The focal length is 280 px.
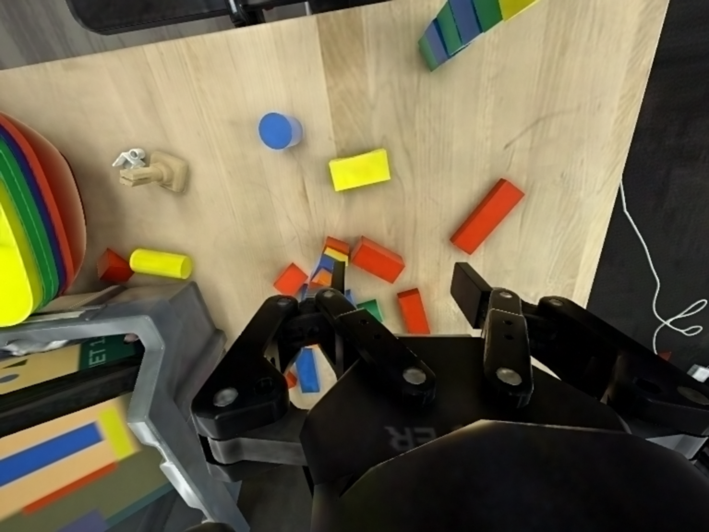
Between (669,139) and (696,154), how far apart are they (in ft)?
0.487

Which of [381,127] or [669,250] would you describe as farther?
[669,250]

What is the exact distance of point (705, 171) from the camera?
1.163 m

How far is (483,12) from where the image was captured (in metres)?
0.161

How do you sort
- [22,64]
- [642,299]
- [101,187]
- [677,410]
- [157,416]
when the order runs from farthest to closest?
[642,299], [22,64], [101,187], [157,416], [677,410]

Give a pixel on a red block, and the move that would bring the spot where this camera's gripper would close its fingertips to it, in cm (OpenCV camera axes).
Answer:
(481,222), offset (12.3, -5.6, 15.8)

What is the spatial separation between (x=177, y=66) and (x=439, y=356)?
0.356 meters

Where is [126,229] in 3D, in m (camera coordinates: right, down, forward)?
(-0.285, -0.046, 0.352)

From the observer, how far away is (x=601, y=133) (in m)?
0.304

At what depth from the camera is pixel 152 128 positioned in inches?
11.88

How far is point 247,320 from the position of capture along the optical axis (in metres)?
0.413

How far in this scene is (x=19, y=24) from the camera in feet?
3.123

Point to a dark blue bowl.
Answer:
(27, 174)

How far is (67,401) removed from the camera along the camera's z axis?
26.2cm

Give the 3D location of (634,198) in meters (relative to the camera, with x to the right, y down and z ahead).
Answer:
(1.209, -0.293, 1.212)

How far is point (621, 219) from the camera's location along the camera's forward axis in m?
1.254

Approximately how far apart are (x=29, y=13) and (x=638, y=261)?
261.4 cm

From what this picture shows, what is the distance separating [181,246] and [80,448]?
22.9 centimetres

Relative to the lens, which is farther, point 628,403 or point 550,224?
point 550,224
